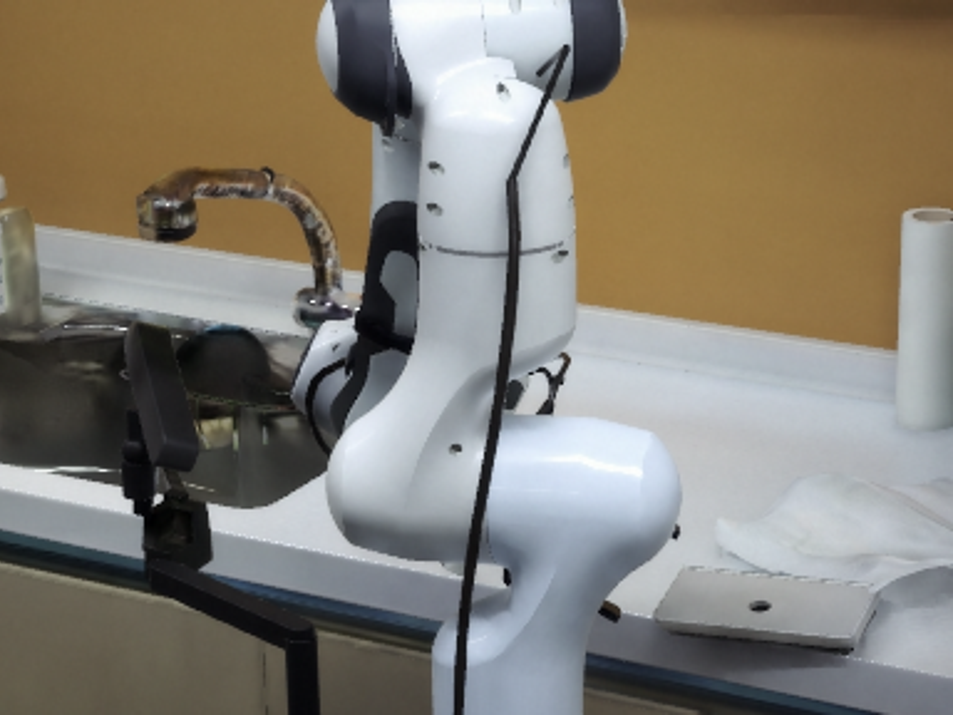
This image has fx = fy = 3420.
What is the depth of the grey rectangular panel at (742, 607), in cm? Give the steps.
True span ≈ 18.3 cm
Edge pixels: (660, 599), (870, 620)
Span in pixels = √((870 − 660)² + (620 − 599)²) = 211 px
Depth = focal length × true span ÷ span in pixels = 3420 × 18.3 ÷ 211 = 296.6 cm
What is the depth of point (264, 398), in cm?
364.4
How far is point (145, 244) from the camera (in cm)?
392.9
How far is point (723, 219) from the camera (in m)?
3.541
